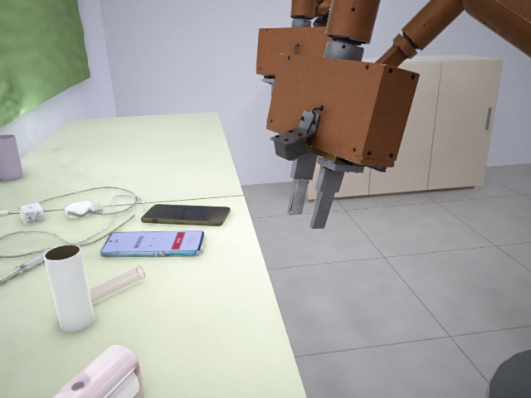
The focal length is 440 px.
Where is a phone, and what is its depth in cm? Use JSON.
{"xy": [123, 242], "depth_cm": 75.4}
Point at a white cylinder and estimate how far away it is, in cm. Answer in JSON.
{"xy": [61, 277], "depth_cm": 52.2}
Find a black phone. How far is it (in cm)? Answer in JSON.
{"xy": [184, 217], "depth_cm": 84.5}
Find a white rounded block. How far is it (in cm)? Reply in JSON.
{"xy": [72, 213], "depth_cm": 86.9}
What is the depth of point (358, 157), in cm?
37.4
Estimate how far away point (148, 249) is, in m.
0.729
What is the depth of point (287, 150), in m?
0.412
